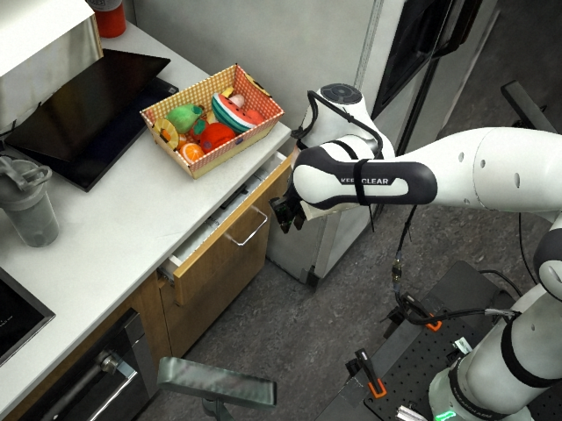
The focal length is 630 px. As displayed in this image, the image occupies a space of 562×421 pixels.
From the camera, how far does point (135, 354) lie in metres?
1.534

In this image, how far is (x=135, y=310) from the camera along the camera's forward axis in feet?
4.594

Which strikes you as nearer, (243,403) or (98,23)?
(243,403)

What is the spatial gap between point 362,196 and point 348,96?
19.6cm

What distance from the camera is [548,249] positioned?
0.721m

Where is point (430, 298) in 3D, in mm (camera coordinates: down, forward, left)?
(206, 1474, -350)

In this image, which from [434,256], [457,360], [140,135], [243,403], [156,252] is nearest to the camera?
[243,403]

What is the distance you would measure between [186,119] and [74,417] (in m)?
0.727

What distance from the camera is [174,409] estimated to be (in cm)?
201.7

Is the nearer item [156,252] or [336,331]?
[156,252]

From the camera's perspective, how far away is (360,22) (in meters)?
1.261

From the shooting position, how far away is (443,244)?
95.39 inches

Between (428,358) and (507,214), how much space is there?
4.311 feet

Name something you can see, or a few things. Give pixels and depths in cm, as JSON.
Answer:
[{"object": "green pear plush toy", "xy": [183, 114], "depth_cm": 140.0}]

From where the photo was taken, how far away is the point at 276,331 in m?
2.181

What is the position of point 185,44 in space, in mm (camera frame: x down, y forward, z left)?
(-452, 1710, 259)

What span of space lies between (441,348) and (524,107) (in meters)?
0.560

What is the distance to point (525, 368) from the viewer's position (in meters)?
0.930
